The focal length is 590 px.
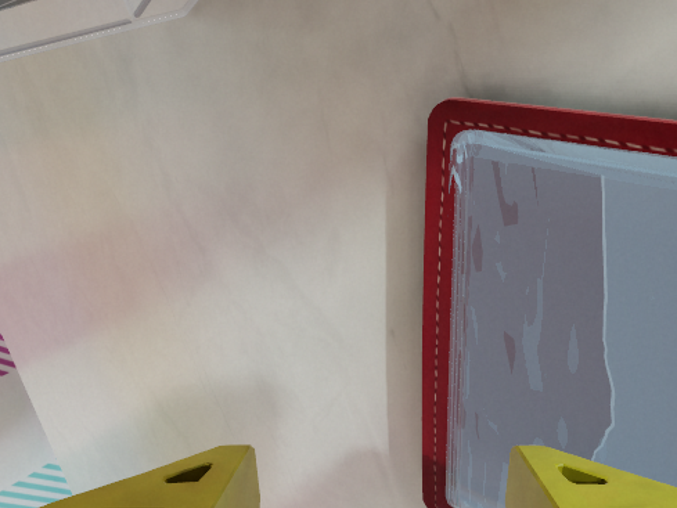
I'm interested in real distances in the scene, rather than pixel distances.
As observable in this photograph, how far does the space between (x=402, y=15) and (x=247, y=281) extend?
0.102m

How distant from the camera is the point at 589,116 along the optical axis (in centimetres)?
8.8

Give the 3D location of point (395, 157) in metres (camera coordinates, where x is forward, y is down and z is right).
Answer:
(0.128, -0.021, 0.012)

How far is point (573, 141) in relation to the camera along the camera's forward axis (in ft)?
0.299

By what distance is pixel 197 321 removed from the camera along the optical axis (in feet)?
0.735

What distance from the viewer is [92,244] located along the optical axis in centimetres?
27.0

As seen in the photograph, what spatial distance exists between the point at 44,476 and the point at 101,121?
1.364ft

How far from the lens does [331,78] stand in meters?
0.133

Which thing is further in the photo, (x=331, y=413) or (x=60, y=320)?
(x=60, y=320)

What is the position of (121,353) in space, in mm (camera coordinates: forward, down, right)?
(295, 49, -106)

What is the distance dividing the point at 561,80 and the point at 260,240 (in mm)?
102

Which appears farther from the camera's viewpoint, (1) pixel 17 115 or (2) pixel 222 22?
(1) pixel 17 115

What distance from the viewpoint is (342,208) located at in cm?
14.5

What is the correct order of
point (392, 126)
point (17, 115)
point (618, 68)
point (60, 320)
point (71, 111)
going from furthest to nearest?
1. point (60, 320)
2. point (17, 115)
3. point (71, 111)
4. point (392, 126)
5. point (618, 68)

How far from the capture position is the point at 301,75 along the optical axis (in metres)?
0.139

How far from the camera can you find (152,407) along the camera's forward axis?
11.46 inches

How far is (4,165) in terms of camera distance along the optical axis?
0.316m

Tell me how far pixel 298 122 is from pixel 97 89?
0.105 meters

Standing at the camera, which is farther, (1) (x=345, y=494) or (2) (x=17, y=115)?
(2) (x=17, y=115)

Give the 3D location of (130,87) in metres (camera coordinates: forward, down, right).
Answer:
(0.197, -0.055, -0.068)

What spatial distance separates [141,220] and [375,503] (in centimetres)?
13.1

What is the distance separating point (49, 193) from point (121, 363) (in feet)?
0.292

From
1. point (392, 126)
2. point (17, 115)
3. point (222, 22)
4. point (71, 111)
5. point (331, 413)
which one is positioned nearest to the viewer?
point (392, 126)
